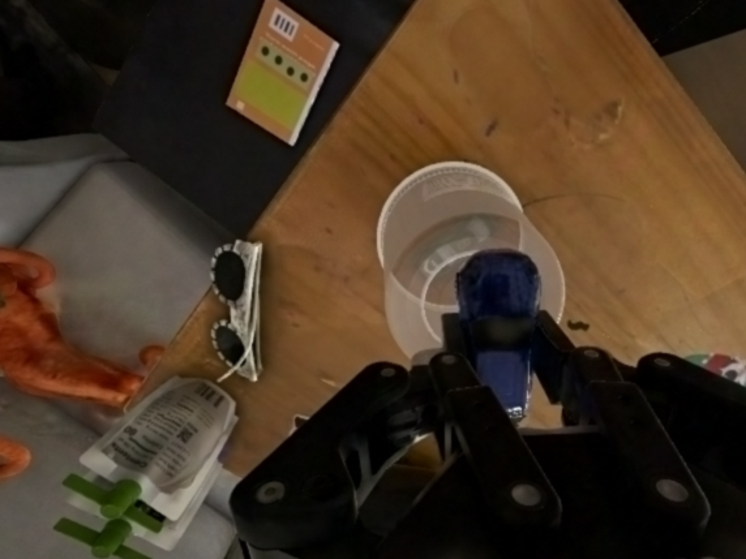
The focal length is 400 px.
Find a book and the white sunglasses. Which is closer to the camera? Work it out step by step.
Book: at (284, 91), depth ≈ 72.8 cm
White sunglasses: at (231, 338), depth ≈ 32.9 cm
Compare the depths: 32.9 < 72.8
Closer: white sunglasses
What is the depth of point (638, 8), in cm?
76.2
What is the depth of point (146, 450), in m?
0.296
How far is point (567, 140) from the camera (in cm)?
29.1
